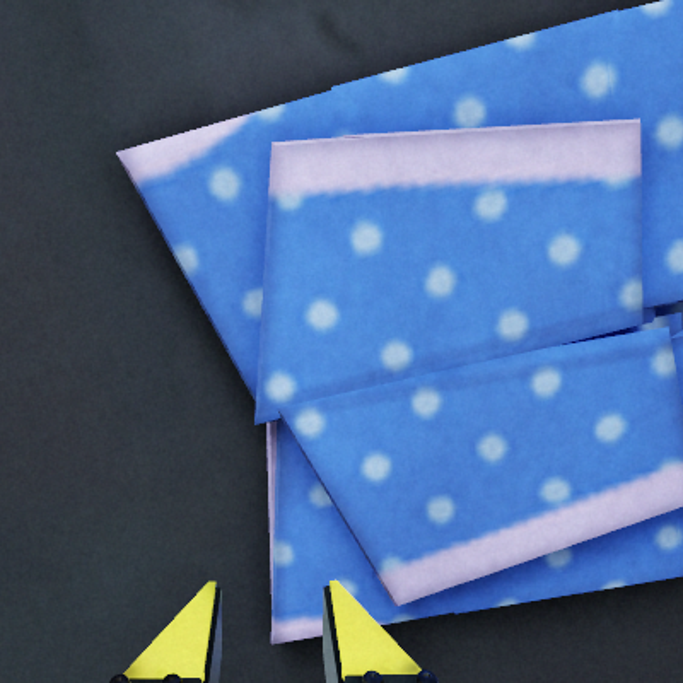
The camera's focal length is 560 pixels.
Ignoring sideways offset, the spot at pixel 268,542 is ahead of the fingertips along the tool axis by 5 centimetres.
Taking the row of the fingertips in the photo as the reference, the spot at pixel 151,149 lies above it.
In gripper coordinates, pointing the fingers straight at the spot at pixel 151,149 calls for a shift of 4 centimetres left and 12 centimetres up.
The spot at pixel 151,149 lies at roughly 16 centimetres from the camera.
